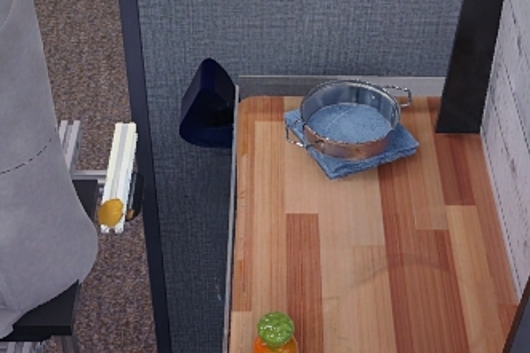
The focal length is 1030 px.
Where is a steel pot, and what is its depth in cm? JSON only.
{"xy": [380, 97], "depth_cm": 103.0}
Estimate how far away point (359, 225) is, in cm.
94.2
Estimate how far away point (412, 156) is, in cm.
101.1
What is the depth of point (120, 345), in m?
1.496
